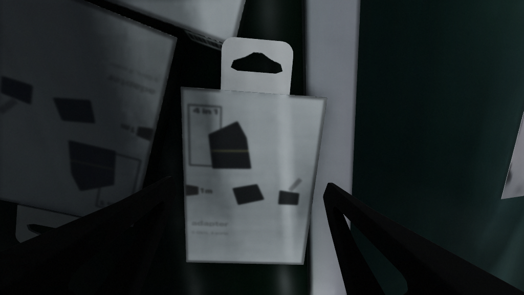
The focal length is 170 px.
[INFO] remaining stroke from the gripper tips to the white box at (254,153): 1.6 cm.
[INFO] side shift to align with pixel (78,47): Left by 9.7 cm.
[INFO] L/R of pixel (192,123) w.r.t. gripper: Left.
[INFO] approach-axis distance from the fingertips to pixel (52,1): 3.9 cm.
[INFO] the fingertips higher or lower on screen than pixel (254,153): Lower.
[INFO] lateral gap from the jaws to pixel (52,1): Left by 10.5 cm.
